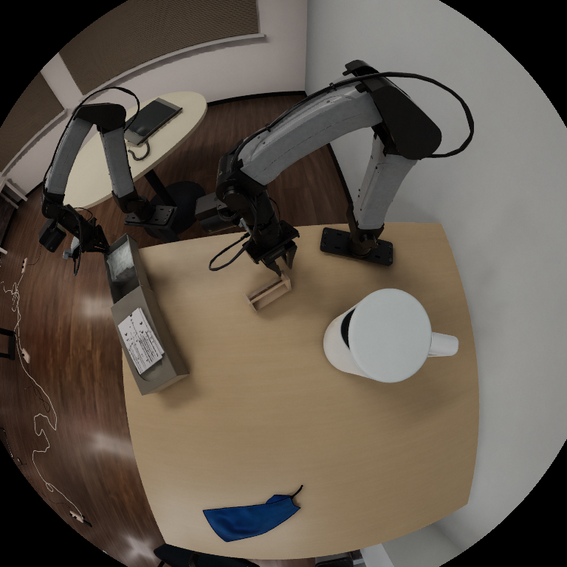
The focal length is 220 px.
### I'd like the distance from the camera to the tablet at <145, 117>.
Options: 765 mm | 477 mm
765 mm

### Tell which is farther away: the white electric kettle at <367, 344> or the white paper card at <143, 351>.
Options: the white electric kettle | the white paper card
the white paper card

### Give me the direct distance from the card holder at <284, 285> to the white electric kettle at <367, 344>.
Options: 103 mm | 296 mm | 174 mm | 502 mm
296 mm

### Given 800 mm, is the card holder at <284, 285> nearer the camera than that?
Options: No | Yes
Yes

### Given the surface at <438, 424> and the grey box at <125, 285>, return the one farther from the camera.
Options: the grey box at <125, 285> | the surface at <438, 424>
the grey box at <125, 285>

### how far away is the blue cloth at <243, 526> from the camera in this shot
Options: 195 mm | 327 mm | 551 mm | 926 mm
327 mm

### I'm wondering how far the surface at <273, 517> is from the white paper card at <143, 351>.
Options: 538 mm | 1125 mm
538 mm

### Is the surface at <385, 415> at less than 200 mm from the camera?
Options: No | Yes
No

